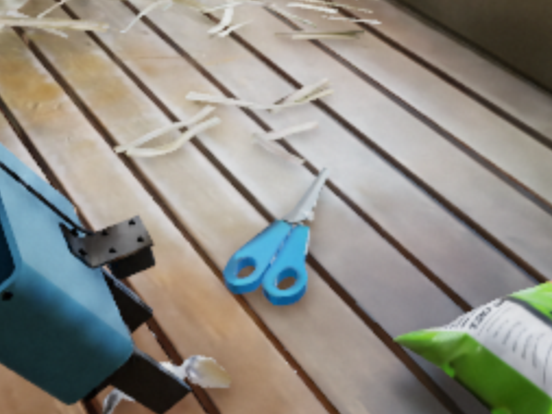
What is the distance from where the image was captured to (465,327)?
566 mm

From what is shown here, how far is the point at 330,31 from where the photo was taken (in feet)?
3.134

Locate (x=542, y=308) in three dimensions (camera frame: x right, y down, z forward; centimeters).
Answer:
(15.0, 5.7, 54.2)

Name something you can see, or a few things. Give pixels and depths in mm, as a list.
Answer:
- wrapped candy [214,378]: 583 mm
- blue scissors [276,253]: 684 mm

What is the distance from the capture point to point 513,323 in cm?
53.6

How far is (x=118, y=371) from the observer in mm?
490

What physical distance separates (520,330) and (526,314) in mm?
15

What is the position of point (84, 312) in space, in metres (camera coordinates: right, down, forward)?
(-0.091, 0.050, 0.451)

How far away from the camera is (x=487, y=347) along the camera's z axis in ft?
1.763

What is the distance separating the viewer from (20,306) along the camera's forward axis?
42.8 cm

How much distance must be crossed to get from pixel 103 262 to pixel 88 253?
0.041 ft

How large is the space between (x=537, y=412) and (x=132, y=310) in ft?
0.815

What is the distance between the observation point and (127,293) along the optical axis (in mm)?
589

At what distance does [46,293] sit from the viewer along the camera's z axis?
1.418 ft
